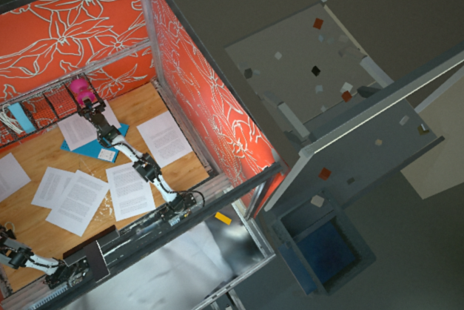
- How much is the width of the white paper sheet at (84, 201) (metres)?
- Somewhere near 0.21 m.
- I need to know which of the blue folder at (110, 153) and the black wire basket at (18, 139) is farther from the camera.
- I think the blue folder.
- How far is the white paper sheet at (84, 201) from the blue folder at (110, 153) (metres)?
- Looks like 0.29 m.
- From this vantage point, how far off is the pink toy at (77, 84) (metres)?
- Estimated at 1.92 m.
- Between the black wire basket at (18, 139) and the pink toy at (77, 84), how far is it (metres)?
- Best guess: 0.38 m.
